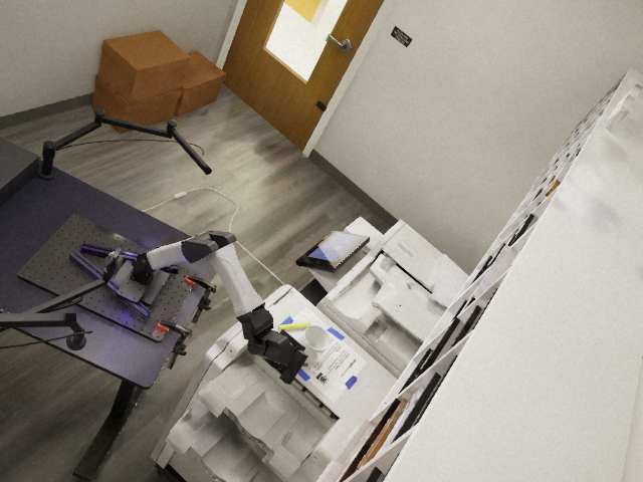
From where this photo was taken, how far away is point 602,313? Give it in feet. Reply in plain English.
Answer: It's about 3.8 feet away.
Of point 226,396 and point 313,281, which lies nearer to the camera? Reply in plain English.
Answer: The nearer one is point 226,396.
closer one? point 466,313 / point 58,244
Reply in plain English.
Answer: Should be point 466,313.
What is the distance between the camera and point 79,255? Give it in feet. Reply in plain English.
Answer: Looks like 5.6 feet.
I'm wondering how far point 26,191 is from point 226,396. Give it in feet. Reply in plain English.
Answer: approx 3.2 feet
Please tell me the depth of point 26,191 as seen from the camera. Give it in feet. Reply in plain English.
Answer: Roughly 6.0 feet from the viewpoint.
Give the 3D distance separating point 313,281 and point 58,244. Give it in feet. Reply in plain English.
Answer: That's roughly 3.1 feet.
